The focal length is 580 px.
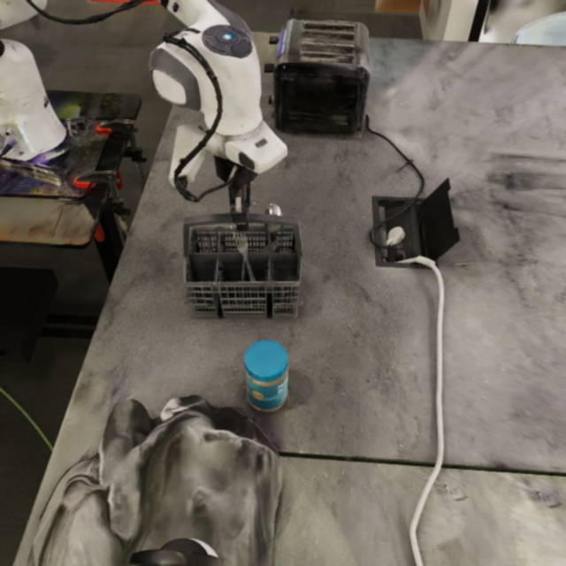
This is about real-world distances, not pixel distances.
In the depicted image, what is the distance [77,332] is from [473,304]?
4.686 ft

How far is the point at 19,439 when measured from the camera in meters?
2.018

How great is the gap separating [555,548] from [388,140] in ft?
3.327

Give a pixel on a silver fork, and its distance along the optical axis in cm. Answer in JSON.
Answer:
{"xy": [242, 249], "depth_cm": 111.0}

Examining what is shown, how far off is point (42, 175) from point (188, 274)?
0.535 m

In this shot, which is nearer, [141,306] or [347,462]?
[347,462]

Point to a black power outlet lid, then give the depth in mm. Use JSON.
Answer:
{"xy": [438, 201], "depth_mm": 1333}

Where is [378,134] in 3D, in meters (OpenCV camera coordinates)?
(0.253, -0.394, 1.545)

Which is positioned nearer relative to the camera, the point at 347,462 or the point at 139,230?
the point at 347,462

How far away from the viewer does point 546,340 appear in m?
1.140

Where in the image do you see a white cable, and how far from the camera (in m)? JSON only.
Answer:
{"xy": [439, 401], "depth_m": 1.043}

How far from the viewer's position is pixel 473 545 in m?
0.900

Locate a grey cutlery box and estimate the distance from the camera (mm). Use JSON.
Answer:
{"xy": [228, 273], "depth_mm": 1166}

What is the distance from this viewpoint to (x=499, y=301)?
3.947 ft

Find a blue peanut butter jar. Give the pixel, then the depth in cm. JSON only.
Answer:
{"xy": [257, 391], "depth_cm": 98.0}

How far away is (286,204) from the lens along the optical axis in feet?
4.552

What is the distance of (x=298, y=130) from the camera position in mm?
1565

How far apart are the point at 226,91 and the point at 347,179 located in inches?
27.01

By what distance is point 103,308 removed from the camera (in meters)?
1.185

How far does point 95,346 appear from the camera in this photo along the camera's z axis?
112.5 centimetres

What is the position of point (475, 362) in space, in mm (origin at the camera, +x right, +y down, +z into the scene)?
(367, 151, 1107)

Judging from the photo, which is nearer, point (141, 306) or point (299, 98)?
point (141, 306)
